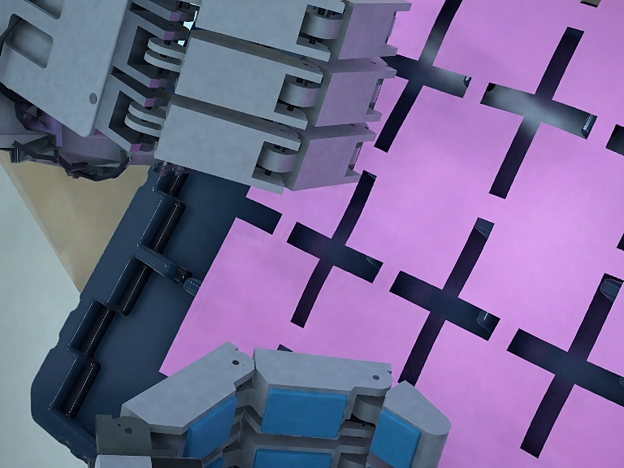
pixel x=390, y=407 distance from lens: 25 inches
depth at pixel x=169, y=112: 28 inches
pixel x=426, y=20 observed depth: 34 inches
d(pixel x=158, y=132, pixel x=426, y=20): 8 inches
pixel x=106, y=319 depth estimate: 38 inches
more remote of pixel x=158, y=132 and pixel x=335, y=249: pixel x=335, y=249
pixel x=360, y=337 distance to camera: 32 inches
